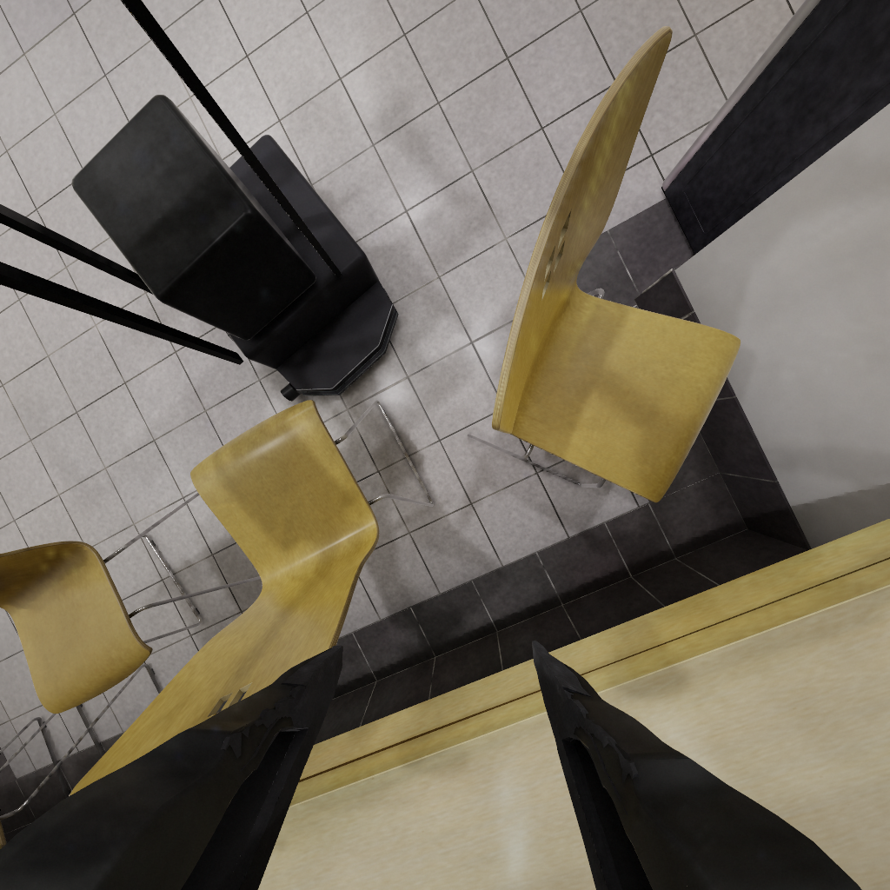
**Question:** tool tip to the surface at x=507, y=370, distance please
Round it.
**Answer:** 23 cm

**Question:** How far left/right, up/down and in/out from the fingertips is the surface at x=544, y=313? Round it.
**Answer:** right by 15 cm, up by 32 cm, forward by 25 cm

